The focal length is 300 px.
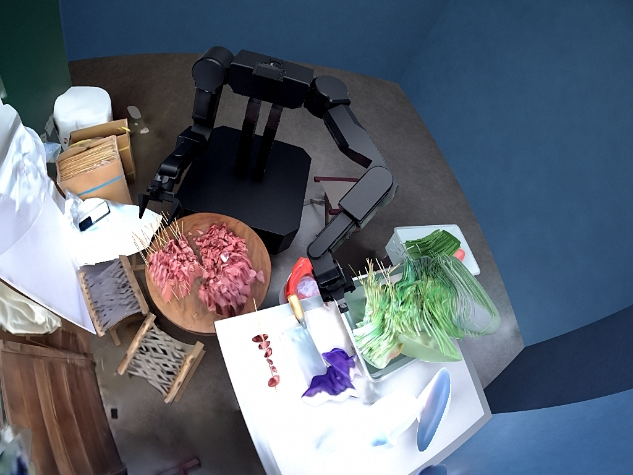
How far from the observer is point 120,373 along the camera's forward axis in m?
0.82

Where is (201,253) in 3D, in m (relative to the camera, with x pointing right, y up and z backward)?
(-0.431, -0.059, -1.048)

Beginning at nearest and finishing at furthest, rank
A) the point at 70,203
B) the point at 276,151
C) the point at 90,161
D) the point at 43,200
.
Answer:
the point at 43,200, the point at 70,203, the point at 90,161, the point at 276,151

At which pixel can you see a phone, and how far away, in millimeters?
(96, 214), 1058 millimeters

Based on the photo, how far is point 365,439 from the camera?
0.68 meters

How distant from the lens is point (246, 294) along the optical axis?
3.379ft

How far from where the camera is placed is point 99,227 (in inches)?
41.52

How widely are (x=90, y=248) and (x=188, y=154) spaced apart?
1.957 ft

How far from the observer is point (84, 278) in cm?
93.6

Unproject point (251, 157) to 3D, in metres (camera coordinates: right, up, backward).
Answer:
(-0.345, 0.424, -1.501)

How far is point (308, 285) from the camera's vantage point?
1.27 metres

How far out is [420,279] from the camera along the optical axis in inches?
40.19

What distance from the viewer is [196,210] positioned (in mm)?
1252

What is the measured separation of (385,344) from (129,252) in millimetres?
1044

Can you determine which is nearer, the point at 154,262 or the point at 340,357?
the point at 340,357

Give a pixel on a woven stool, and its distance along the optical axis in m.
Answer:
(160, 356), 0.923 m

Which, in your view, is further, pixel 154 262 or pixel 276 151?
pixel 276 151

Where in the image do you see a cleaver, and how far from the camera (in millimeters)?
(306, 359), 844 millimeters

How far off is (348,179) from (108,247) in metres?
1.28

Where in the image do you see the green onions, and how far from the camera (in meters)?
(454, 295), 0.957 meters

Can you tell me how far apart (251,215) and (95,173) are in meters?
0.75
